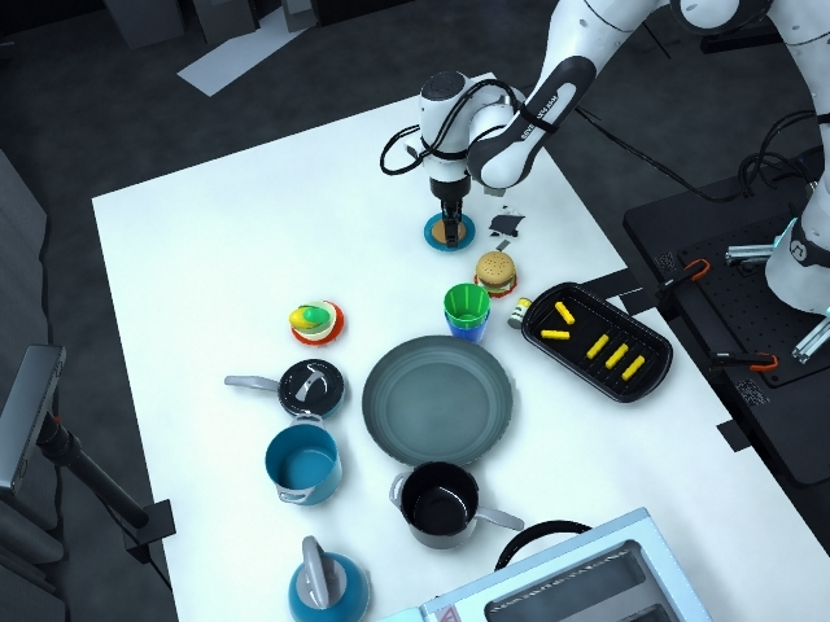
(1) Across, is the toy hamburger bigger than 0.09 meters? True or false?
Solution: False.
(2) I'm about to grab the teal pot @ x=308, y=469. How wide is it? Use meters. Round it.
Solution: My estimate is 0.1 meters.
(3) Based on this photo, what's the distance between the teal frying pan @ x=245, y=381 and the black baking tray @ x=581, y=305? Use meters. Round it.
Solution: Close to 0.6 meters.
